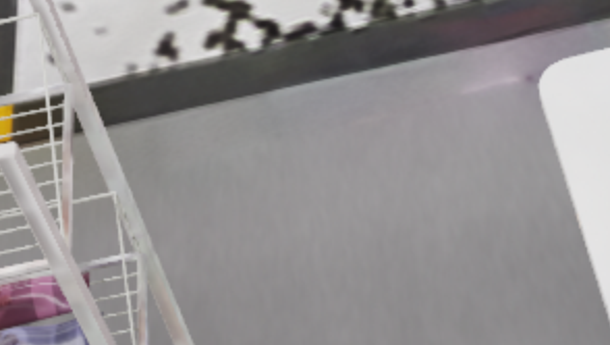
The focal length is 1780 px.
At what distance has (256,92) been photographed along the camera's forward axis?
3.181 meters

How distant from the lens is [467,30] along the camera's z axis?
10.419ft

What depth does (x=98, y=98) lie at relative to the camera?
3263 mm

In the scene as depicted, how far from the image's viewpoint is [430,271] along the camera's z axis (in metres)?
2.791

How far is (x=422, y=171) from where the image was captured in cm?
295.1

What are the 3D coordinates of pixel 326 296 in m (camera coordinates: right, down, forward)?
(0.034, 0.194, 2.803)

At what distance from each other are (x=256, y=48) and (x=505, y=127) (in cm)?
53.2

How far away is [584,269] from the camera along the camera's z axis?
2.724m

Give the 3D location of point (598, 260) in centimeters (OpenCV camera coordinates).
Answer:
(28.8, 8.6, 173.8)

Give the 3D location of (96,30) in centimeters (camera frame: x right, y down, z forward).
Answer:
(-39.2, -26.7, 340.6)

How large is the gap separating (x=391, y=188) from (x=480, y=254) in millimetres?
224

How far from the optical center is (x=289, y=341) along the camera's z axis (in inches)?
108.38

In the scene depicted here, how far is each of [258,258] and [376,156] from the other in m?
0.277

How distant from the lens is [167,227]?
2990mm

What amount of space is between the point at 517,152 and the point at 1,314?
1.227 metres

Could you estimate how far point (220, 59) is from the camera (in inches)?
128.61
